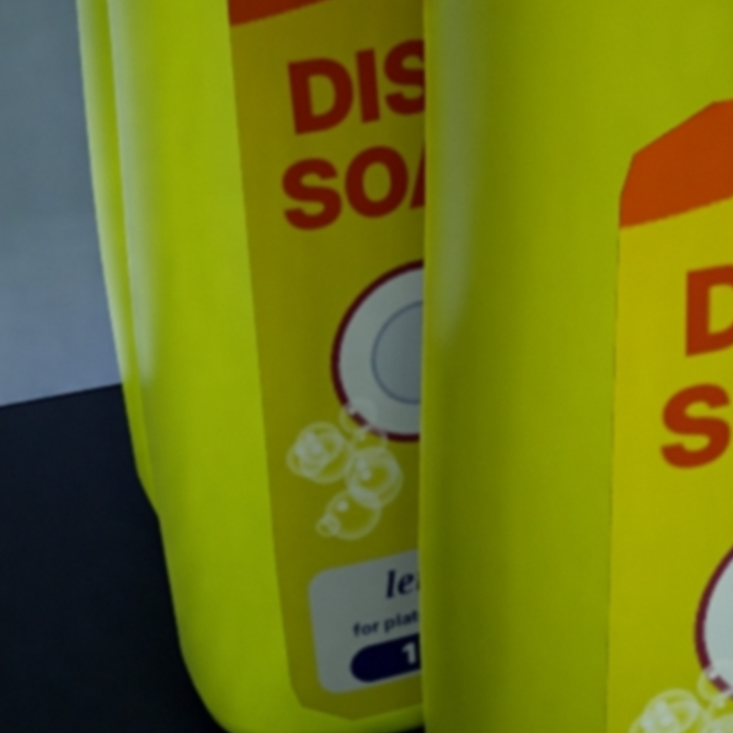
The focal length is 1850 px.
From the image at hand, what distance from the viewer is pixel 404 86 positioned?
27.9 centimetres

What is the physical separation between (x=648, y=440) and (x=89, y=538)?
214mm

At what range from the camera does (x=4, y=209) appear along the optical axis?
1.463 ft

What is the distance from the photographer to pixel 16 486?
43.0cm

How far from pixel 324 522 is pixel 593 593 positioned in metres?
0.087

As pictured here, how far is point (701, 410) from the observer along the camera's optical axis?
22.0 cm

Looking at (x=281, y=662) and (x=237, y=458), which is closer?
(x=237, y=458)

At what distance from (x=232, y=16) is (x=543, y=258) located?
7.8cm

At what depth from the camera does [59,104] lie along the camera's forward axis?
1.435 ft

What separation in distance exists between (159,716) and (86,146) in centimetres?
15.0

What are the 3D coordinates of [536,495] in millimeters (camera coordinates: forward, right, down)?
(227, 21, 16)

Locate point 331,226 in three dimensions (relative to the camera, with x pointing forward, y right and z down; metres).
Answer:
(0.286, -0.005, -0.021)

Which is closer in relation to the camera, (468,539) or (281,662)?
(468,539)

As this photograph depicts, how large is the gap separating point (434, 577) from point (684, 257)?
0.219 ft

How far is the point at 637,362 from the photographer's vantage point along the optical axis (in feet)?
0.707

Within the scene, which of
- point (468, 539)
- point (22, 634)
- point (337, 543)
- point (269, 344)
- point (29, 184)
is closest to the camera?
point (468, 539)

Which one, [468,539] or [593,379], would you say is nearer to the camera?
[593,379]

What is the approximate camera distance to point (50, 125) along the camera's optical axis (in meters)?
0.439

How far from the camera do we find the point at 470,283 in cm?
22.3

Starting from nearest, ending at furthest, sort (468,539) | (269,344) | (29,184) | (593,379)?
(593,379) < (468,539) < (269,344) < (29,184)

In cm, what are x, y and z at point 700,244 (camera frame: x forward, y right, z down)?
(20.9, 3.8, -1.4)

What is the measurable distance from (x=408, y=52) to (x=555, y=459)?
80 millimetres

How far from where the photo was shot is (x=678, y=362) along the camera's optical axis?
0.216 m
